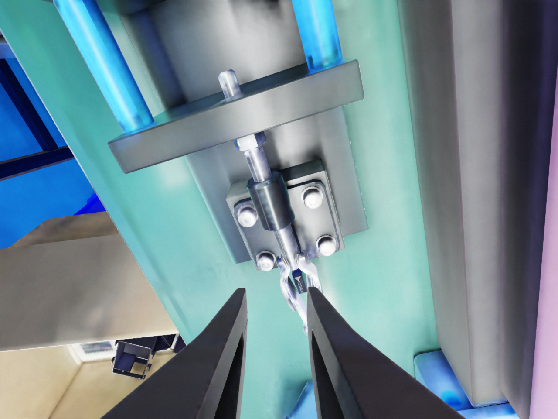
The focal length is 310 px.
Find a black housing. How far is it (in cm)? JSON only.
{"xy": [126, 352], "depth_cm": 82.9}
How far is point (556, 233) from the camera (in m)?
0.124
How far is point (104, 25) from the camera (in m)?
0.116
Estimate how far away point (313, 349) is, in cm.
9.9
